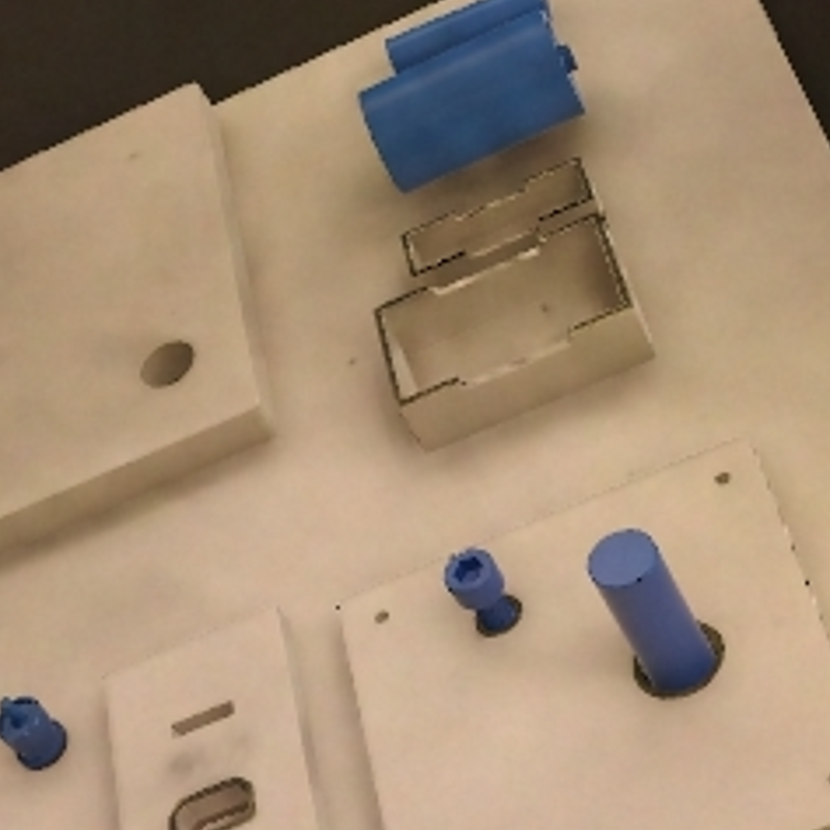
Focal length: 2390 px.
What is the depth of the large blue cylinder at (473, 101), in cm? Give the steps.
Actual size ≈ 6.2 cm
Edges: (375, 147), (574, 55)
Apparent size = √((574 − 375)² + (147 − 55)²) = 219 px
Distance from the camera = focal length × actual size / apparent size = 2390 × 6.2 / 219 = 67.7 cm
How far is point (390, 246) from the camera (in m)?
0.690
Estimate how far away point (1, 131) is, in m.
0.824
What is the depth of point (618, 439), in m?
0.607
